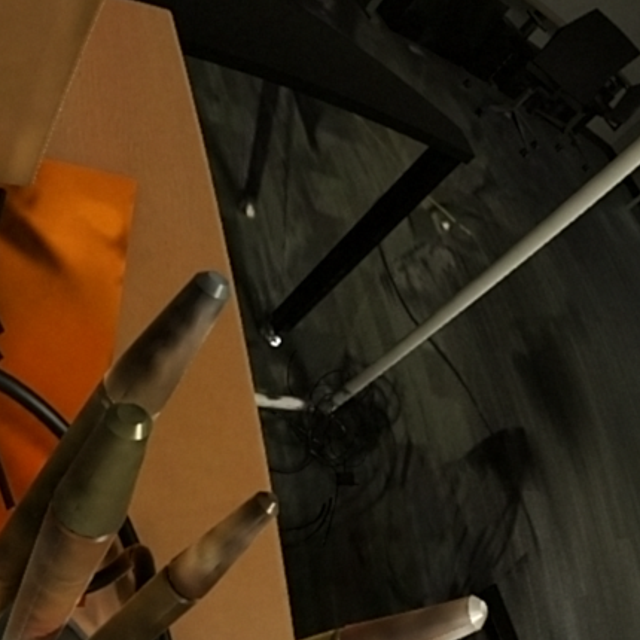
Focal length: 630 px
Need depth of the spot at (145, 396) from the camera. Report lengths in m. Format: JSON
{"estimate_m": 0.07}
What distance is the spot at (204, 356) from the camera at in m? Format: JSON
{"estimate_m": 0.25}
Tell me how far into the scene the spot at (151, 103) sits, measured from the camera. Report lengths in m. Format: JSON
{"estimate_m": 0.34}
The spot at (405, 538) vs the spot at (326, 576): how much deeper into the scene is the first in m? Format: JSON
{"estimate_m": 0.20}
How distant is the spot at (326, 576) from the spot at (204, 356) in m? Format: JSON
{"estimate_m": 1.21}
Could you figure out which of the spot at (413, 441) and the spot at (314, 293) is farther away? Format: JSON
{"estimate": "spot at (413, 441)"}
